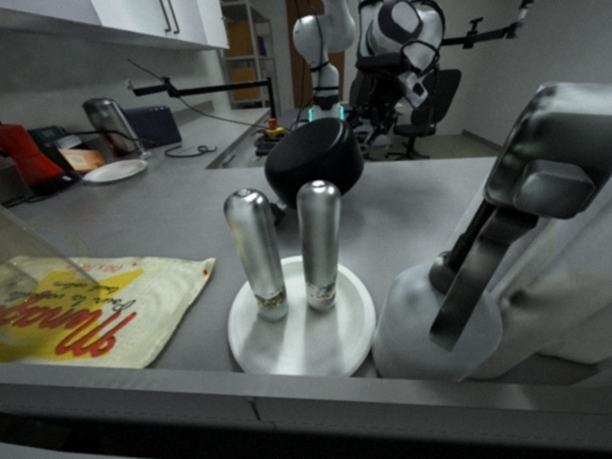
1. The spray bottle seen at (552, 133) and the red coffee pot seen at (4, 138): which of them is farther from the lens? Format: JSON
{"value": "red coffee pot"}
2. What distance separates the point at (295, 421) from the red coffee pot seen at (4, 138)? Answer in centimetres. Format: JSON
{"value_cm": 116.6}
3. What is the direct line distance between the point at (448, 426) and the spray bottle seen at (552, 133)? Answer in centimetres. Format: JSON
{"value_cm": 27.6}
4. How far does the point at (565, 378) lie from the point of view of this shot? Answer in centimetres. Format: JSON
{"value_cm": 26.0}
